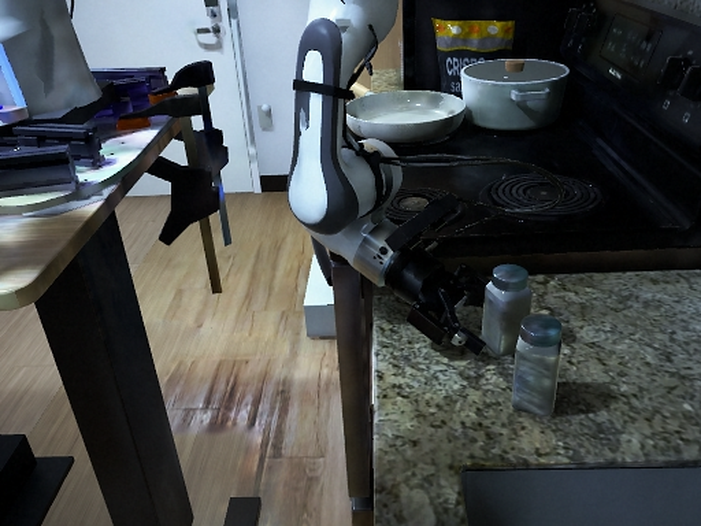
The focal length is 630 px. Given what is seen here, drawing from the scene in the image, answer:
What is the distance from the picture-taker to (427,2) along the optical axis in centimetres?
165.7

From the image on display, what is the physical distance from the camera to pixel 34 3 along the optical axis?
0.666 meters

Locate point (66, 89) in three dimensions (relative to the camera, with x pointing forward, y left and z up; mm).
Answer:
(707, 321, 196)

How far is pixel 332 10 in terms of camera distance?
28.91 inches

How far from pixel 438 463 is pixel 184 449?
1372 mm

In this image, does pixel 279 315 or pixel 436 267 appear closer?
pixel 436 267

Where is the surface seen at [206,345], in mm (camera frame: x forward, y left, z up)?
(2325, 537, -308)

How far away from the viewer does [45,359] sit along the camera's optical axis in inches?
90.74

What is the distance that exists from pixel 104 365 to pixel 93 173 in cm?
22.2

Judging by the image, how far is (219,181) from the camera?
1009 millimetres

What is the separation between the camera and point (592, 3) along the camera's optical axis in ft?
4.644

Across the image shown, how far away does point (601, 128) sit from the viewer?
1.352 metres

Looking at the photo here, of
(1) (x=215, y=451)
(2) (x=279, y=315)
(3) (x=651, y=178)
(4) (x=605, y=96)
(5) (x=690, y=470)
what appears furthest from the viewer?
(2) (x=279, y=315)

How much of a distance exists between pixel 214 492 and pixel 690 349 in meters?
1.325

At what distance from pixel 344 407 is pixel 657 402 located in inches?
23.02

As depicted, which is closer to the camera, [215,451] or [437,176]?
[437,176]

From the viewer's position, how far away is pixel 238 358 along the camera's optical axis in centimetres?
224.9
